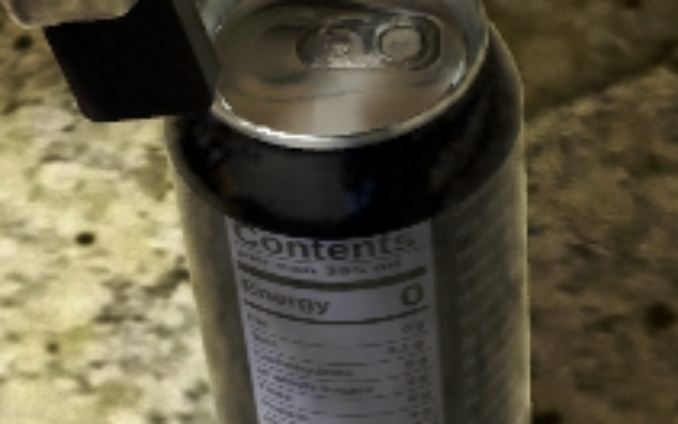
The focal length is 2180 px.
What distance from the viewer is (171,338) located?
1.637ft

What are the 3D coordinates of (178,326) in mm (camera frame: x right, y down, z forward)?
(-37, 26, 502)

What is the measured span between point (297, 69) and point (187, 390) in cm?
12.5

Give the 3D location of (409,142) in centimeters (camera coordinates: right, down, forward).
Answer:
(1.2, -1.2, 37.1)

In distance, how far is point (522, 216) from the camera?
16.02 inches

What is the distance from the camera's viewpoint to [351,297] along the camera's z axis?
0.386m

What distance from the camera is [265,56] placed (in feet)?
1.272

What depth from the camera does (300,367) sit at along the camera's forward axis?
0.403 meters

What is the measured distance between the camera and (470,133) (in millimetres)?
377

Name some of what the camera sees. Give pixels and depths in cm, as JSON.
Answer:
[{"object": "drink can", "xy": [310, 207], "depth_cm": 37.2}]

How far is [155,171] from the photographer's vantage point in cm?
53.6

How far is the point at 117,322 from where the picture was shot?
50.4 centimetres

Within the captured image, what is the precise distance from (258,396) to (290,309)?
0.032 m
